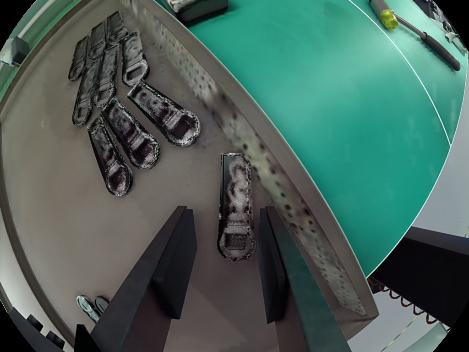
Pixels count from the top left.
the point at <203, 83> L/R of the gripper: left
shift to point the jaws at the point at <37, 211> (m; positive means left and up): (0.172, -0.010)
end effector to the dark elongated slab at pixel <241, 223> axial (m): 0.008
required TCP move to reach the point at <155, 111> (m; count left and up and forward as positive): (0.041, 0.055, 0.029)
forward gripper travel left to the point at <37, 211> (m): 0.008
